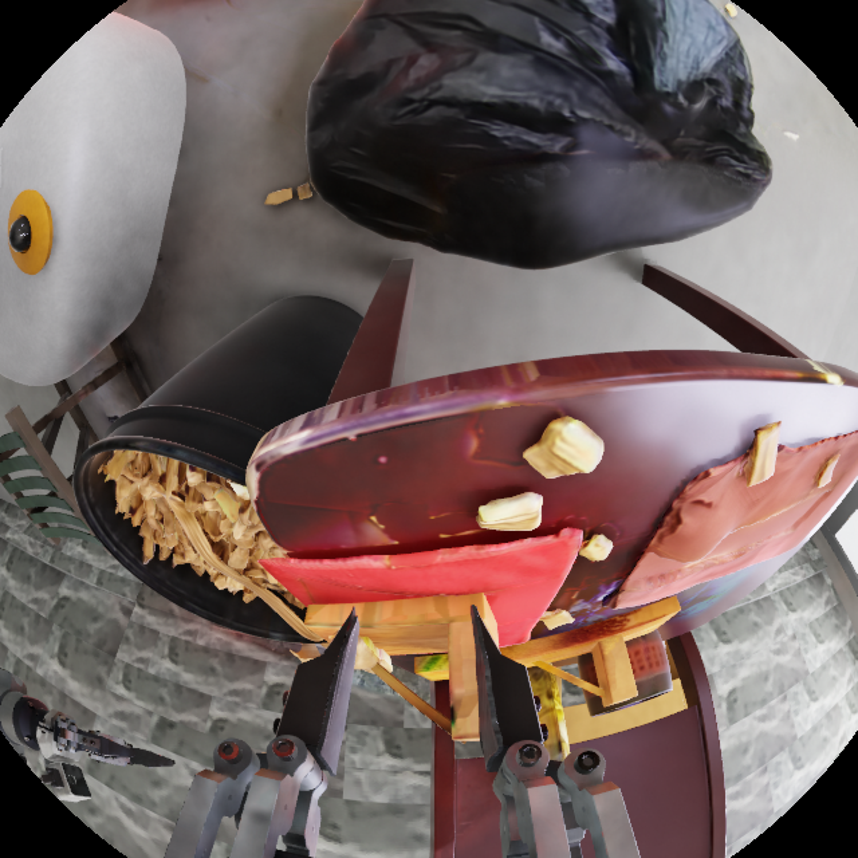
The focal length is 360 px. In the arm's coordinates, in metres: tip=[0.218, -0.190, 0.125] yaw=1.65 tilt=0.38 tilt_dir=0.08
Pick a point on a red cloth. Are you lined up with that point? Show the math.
Red cloth: pixel (491, 571)
Going straight down, the gripper lands at: (417, 529)
Gap right in the image ≈ 0.035 m
Gap up in the image ≈ -0.026 m
Image right, in the arm's axes = (cos(yaw), sin(yaw)) = (cos(1.65), sin(1.65)) = (-0.079, 0.997)
Image up, in the arm's axes = (-sin(yaw), cos(yaw)) = (-0.997, -0.079)
Move = gap right × image right + gap up × image up = 0.035 × (-0.079, 0.997) + (-0.026) × (-0.997, -0.079) = (0.023, 0.037) m
Goal = tip + move = (0.218, -0.190) + (0.023, 0.037) = (0.241, -0.153) m
Length of the move = √(0.023² + 0.037²) = 0.044 m
Lined up (within 0.02 m)? 0.044 ≥ 0.02, so no
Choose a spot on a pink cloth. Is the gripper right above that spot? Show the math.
Pink cloth: pixel (762, 524)
Going straight down, the gripper lands at: (417, 529)
Gap right in the image ≈ 0.234 m
Gap up in the image ≈ -0.029 m
Image right, in the arm's axes = (cos(yaw), sin(yaw)) = (cos(1.65), sin(1.65)) = (-0.079, 0.997)
Image up, in the arm's axes = (-sin(yaw), cos(yaw)) = (-0.997, -0.079)
Move = gap right × image right + gap up × image up = 0.234 × (-0.079, 0.997) + (-0.029) × (-0.997, -0.079) = (0.010, 0.236) m
Goal = tip + move = (0.218, -0.190) + (0.010, 0.236) = (0.228, 0.046) m
Length of the move = √(0.010² + 0.236²) = 0.236 m
Lined up (within 0.02 m)? 0.236 ≥ 0.02, so no
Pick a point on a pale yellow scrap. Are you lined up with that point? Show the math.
Pale yellow scrap: pixel (756, 465)
Going straight down, the gripper lands at: (417, 529)
Gap right in the image ≈ 0.159 m
Gap up in the image ≈ 0.040 m
Image right, in the arm's axes = (cos(yaw), sin(yaw)) = (cos(1.65), sin(1.65)) = (-0.079, 0.997)
Image up, in the arm's axes = (-sin(yaw), cos(yaw)) = (-0.997, -0.079)
Move = gap right × image right + gap up × image up = 0.159 × (-0.079, 0.997) + 0.040 × (-0.997, -0.079) = (-0.052, 0.155) m
Goal = tip + move = (0.218, -0.190) + (-0.052, 0.155) = (0.166, -0.035) m
Length of the move = √((-0.052)² + 0.155²) = 0.163 m
Lined up (within 0.02 m)? 0.163 ≥ 0.02, so no
